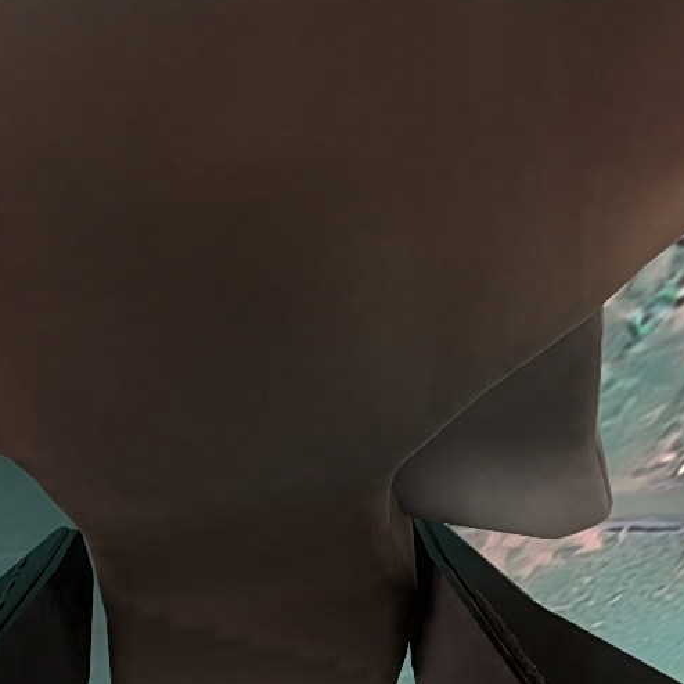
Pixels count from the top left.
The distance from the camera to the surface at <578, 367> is 0.109 m.
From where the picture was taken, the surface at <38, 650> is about 0.115 m away.
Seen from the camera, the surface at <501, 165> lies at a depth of 0.080 m.
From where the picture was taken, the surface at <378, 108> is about 0.077 m away.
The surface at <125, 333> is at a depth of 0.091 m.
